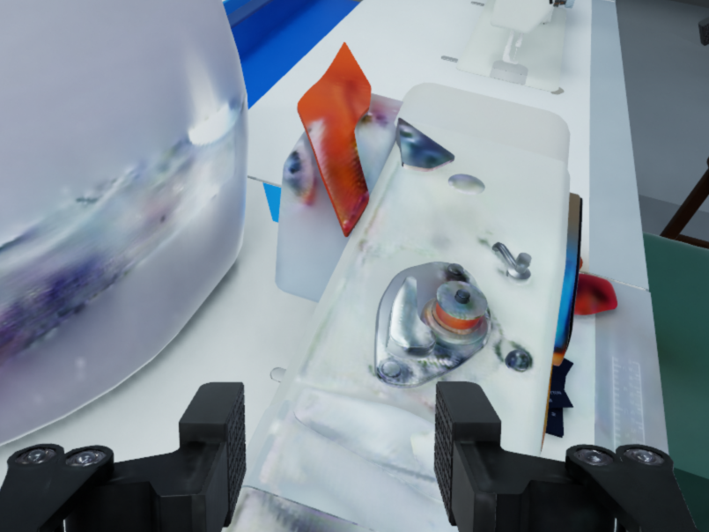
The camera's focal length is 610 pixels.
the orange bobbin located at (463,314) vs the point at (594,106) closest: The orange bobbin located at (463,314)
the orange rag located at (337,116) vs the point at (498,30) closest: The orange rag located at (337,116)
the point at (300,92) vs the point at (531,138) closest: The point at (531,138)
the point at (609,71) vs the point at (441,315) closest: The point at (441,315)
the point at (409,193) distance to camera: 13in
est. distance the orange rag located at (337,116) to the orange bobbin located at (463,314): 7in
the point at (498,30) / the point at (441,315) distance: 45in
